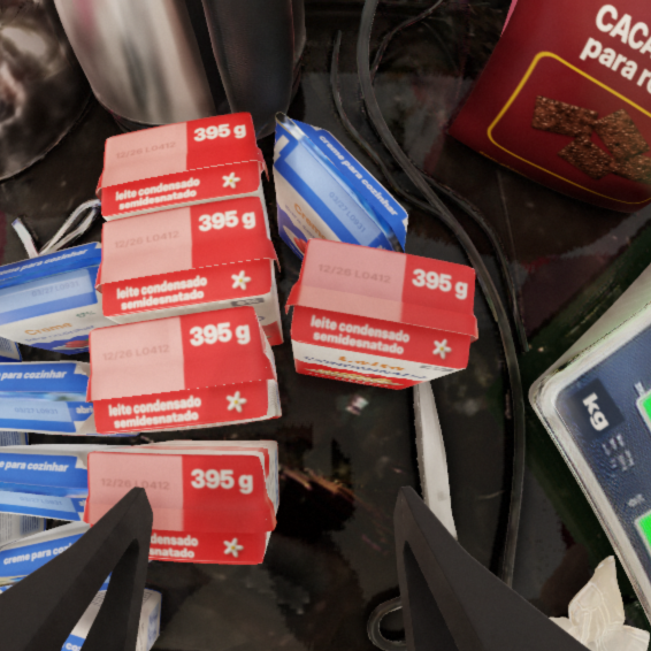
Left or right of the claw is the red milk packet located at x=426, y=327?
Right.
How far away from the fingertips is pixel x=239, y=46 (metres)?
0.160 metres.
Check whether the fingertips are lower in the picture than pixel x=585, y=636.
No.
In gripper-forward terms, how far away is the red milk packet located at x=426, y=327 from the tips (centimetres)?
5.6 centimetres.
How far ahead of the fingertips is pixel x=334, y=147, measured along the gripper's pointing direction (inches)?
5.6 inches.
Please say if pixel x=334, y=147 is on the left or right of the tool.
Right.
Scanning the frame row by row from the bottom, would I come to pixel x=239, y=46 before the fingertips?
No.
